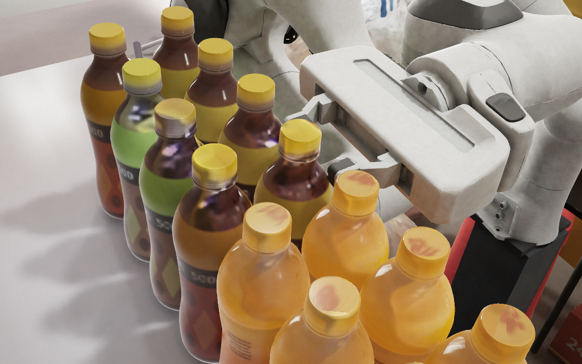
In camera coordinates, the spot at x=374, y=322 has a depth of thirty-nine centimetres.
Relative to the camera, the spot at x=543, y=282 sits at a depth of one hundred eighty-two centimetres.
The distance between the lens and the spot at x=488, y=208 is one hundred thirty centimetres.
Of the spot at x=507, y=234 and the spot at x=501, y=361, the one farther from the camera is the spot at x=507, y=234.
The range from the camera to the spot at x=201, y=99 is fifty-four centimetres.
